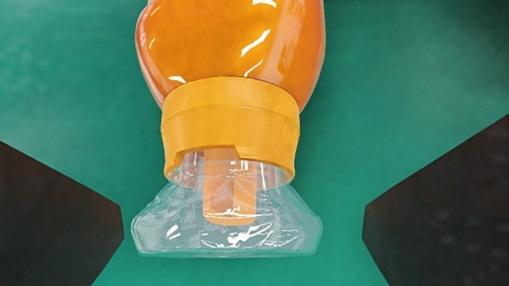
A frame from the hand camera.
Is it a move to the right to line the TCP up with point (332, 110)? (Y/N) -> Y
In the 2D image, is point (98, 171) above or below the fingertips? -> above
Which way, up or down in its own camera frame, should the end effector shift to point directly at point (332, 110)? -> up
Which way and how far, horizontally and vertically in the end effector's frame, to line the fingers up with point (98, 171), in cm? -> 9.1 cm left and 2.1 cm down
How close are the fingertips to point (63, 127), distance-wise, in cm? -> 17.5 cm
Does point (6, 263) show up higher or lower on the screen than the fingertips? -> lower
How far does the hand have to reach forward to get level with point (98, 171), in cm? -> 8.8 cm
